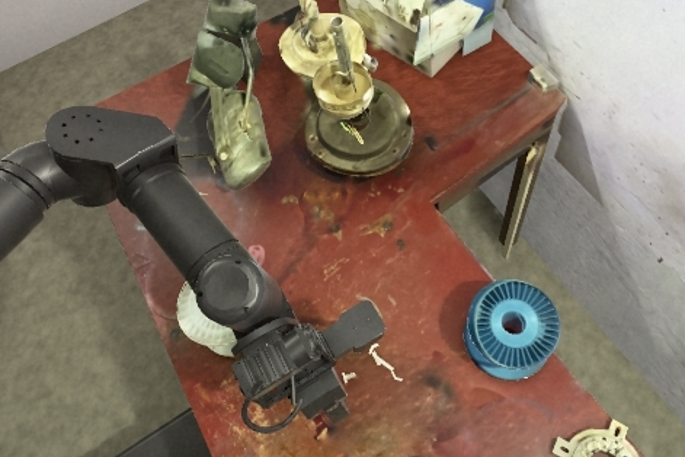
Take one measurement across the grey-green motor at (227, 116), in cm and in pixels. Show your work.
Physical span: about 10.2 cm
Edges: (206, 120), (261, 110)
Span in pixels = sqrt((261 - 206)^2 + (120 - 110)^2) = 56 px
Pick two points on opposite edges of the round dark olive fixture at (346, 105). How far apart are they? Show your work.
Physical span: about 18.6 cm
Edges: (305, 136), (380, 80)
Span in pixels = sqrt((380 - 305)^2 + (136 - 80)^2) = 94 px
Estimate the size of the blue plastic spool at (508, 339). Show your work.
Physical span: about 15.8 cm
Edges: (496, 378), (527, 283)
Span in pixels = sqrt((527 - 496)^2 + (378 - 283)^2) = 100 px
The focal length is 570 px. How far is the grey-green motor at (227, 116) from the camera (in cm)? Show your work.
Distance = focal length * physical span / span in pixels = 570 * 10.2 / 56 = 103.8 cm
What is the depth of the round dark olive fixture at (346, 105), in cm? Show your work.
Distance = focal length * physical span / span in pixels = 570 * 18.6 / 94 = 112.8 cm
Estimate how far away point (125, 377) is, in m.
1.650
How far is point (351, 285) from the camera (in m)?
0.982
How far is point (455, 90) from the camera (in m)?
1.175
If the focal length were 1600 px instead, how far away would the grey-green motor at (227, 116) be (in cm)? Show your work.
Distance = focal length * physical span / span in pixels = 1600 * 10.2 / 56 = 291.4 cm
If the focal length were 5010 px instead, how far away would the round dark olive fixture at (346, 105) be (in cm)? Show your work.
Distance = focal length * physical span / span in pixels = 5010 * 18.6 / 94 = 991.3 cm
